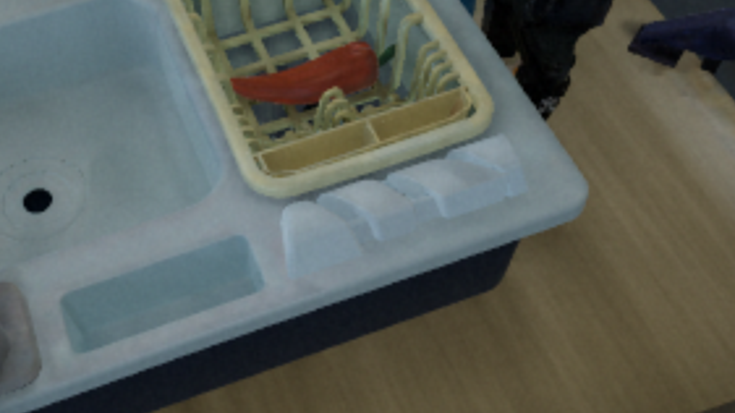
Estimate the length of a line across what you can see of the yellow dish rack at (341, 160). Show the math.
Actual span ≈ 13.3 cm
Opposite edges: (209, 98), (428, 1)
Span in the image = √((428 - 209)² + (98 - 1)²) = 240 px
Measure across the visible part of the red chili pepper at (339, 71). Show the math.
Actual span ≈ 8.7 cm
Opposite edges: (250, 99), (394, 54)
Span in the image = √((394 - 250)² + (99 - 54)²) = 151 px
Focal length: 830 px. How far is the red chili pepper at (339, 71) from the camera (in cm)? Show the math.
Depth = focal length · actual span / span in the image = 830 · 8.7 / 151 = 47.8 cm
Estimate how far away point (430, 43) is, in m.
0.438
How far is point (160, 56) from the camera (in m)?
0.505
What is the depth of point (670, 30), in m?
0.520
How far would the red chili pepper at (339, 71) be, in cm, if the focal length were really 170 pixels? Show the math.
Depth = focal length · actual span / span in the image = 170 · 8.7 / 151 = 9.8 cm
